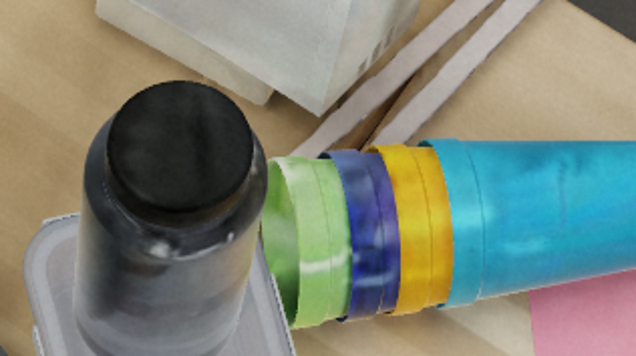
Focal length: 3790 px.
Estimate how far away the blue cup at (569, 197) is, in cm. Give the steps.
Actual size ≈ 7.4 cm
Endpoints: (563, 141), (579, 279)
Apparent size = √((579 − 563)² + (279 − 141)²) = 139 px
Distance from the camera = focal length × actual size / apparent size = 3790 × 7.4 / 139 = 201.8 cm
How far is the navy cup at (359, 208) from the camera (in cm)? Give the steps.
Actual size ≈ 9.0 cm
Endpoints: (353, 148), (372, 317)
Apparent size = √((372 − 353)² + (317 − 148)²) = 170 px
Distance from the camera = focal length × actual size / apparent size = 3790 × 9.0 / 170 = 200.6 cm
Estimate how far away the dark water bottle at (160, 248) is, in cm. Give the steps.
Actual size ≈ 8.4 cm
Endpoints: (78, 238), (251, 259)
Apparent size = √((251 − 78)² + (259 − 238)²) = 174 px
Distance from the camera = focal length × actual size / apparent size = 3790 × 8.4 / 174 = 183.0 cm
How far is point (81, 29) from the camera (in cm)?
208.3
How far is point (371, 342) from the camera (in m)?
2.043
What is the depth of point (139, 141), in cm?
176.8
